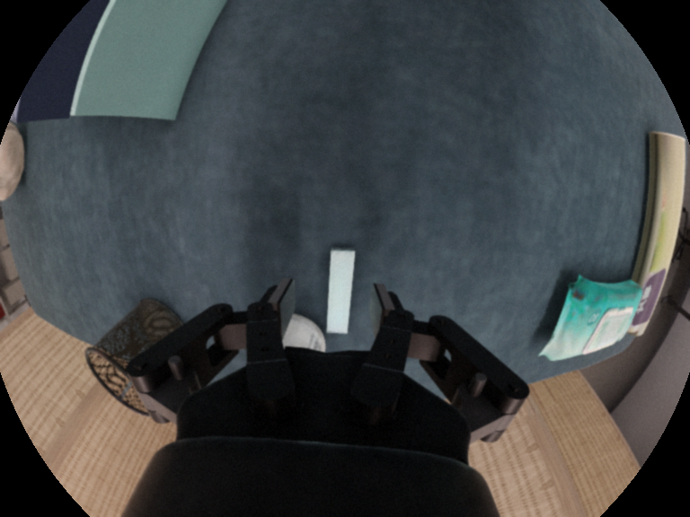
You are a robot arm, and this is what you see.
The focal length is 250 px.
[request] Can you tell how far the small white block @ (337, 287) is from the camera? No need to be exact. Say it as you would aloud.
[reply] Twenty centimetres.
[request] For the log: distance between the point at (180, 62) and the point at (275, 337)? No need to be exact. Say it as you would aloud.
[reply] Twenty centimetres.
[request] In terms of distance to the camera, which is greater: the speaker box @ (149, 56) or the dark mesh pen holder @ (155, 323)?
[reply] The dark mesh pen holder.
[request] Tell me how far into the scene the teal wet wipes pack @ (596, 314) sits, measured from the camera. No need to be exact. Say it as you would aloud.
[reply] Seventeen centimetres.
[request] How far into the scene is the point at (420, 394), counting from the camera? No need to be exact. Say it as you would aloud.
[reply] Six centimetres.
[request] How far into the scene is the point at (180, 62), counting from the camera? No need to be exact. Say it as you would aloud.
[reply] Eleven centimetres.
